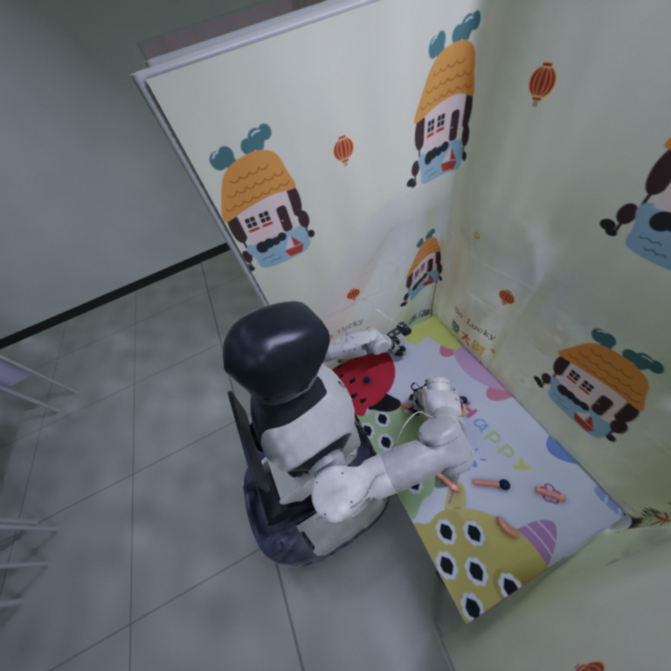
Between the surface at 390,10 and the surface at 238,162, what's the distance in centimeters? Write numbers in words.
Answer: forty-five centimetres
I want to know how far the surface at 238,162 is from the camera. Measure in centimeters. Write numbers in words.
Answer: sixty-seven centimetres
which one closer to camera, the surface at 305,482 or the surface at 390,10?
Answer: the surface at 390,10
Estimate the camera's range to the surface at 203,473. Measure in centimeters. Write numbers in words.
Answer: one hundred eighty-five centimetres
